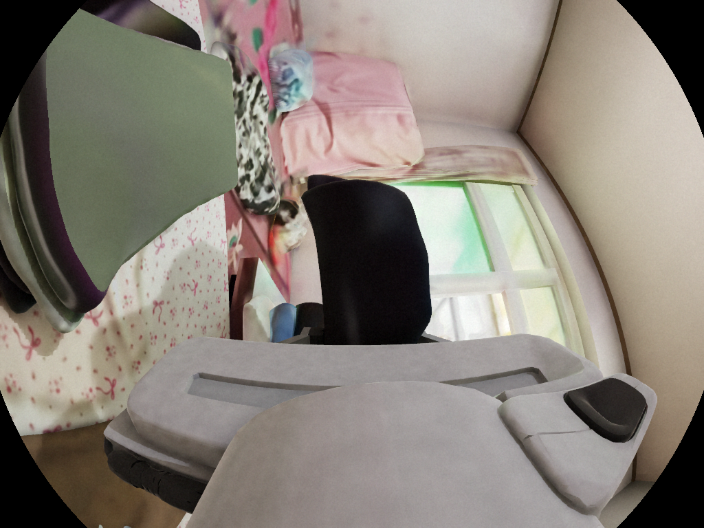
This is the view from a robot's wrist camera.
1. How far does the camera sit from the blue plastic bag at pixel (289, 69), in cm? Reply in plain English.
The camera is 84.8 cm from the blue plastic bag at pixel (289, 69).
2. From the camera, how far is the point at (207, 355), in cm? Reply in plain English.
Maybe 10.1 cm.
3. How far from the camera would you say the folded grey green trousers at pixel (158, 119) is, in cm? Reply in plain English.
Estimated at 13.0 cm.
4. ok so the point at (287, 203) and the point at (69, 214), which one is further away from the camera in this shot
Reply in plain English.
It would be the point at (287, 203).
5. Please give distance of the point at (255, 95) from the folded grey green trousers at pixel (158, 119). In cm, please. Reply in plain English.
It comes to 66.4 cm.
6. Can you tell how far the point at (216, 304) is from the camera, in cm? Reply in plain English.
Roughly 42.3 cm.
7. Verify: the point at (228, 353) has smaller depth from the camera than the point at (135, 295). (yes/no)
yes
